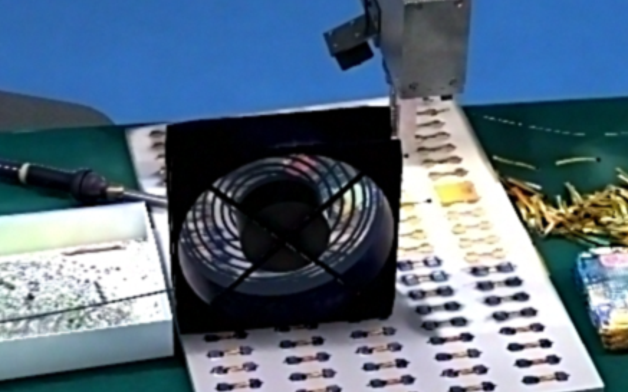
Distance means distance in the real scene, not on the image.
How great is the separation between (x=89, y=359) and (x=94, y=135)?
0.824 feet

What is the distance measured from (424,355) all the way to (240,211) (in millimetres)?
150

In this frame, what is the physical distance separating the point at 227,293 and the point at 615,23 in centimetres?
190.8

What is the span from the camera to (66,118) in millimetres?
2017

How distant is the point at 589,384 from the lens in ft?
3.526

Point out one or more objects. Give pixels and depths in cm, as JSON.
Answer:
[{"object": "black fume fan", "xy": [324, 181], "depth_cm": 107.8}, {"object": "white tray", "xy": [122, 246], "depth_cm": 118.1}, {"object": "work board", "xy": [476, 208], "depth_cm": 121.1}]

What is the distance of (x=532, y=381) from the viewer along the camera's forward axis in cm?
107.6

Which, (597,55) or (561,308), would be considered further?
(597,55)

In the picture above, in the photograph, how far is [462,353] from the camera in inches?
43.11

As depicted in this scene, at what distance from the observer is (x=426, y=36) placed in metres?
1.109

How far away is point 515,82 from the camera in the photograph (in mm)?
2750

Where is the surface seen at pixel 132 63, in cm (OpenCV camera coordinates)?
(-28.8, -21.1, 278.3)

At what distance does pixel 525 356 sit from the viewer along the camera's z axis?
1.093m

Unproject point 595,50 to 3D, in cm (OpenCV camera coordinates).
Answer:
(44.2, -22.9, 282.2)

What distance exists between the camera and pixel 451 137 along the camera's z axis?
4.184 ft

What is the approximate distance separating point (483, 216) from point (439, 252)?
5.0 centimetres
